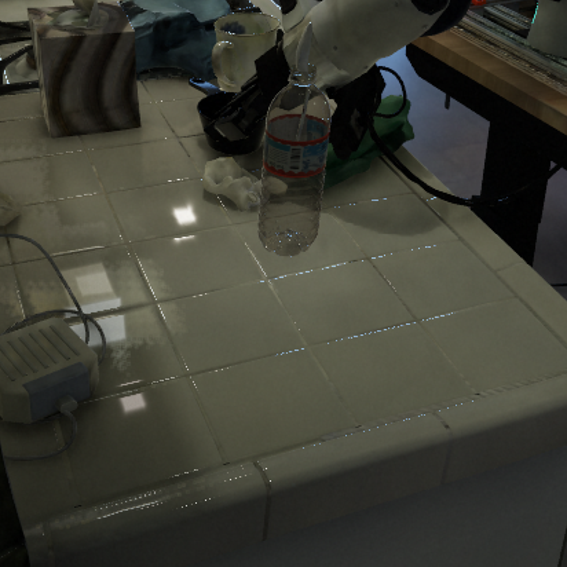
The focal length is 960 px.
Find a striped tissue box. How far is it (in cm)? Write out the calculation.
Location: (68, 86)
Opposite edges: (79, 8), (93, 133)
Apparent size = sqrt((93 - 79)^2 + (133 - 8)^2) = 126 px
True size ≈ 15.8 cm
Depth = focal length * true size / apparent size = 960 * 15.8 / 126 = 120.4 cm
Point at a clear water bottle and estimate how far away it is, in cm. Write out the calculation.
Location: (288, 208)
Opposite edges: (283, 255), (303, 71)
Apparent size = sqrt((303 - 283)^2 + (255 - 71)^2) = 185 px
True size ≈ 19.1 cm
Depth = focal length * true size / apparent size = 960 * 19.1 / 185 = 99.1 cm
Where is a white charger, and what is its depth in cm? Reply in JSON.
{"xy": [70, 365], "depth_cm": 76.1}
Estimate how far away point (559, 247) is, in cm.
277.3
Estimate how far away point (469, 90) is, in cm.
163.2
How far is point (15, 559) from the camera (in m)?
0.55
